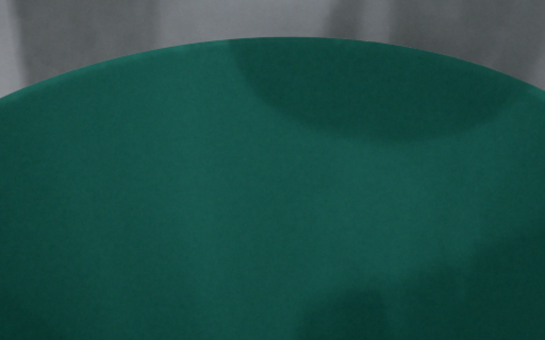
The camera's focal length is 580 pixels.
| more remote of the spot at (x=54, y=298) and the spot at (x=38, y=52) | The spot at (x=38, y=52). |
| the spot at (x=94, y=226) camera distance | 9.3 cm. |
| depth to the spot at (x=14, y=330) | 8.1 cm. |
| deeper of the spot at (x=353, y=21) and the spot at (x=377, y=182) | The spot at (x=353, y=21). |
